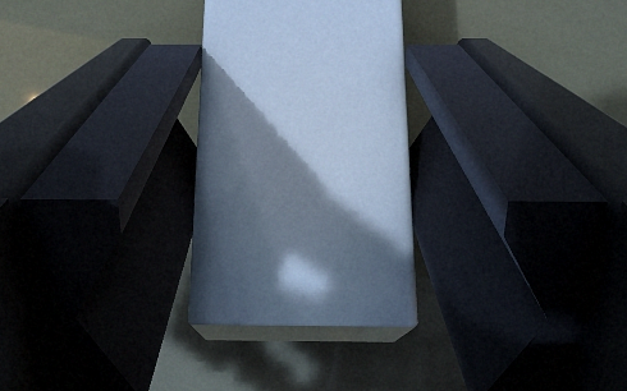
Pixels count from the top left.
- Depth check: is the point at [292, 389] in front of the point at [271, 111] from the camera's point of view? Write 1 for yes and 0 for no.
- 0
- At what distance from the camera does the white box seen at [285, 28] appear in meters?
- Around 0.104 m.
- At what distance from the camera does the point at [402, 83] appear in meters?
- Around 0.102 m.
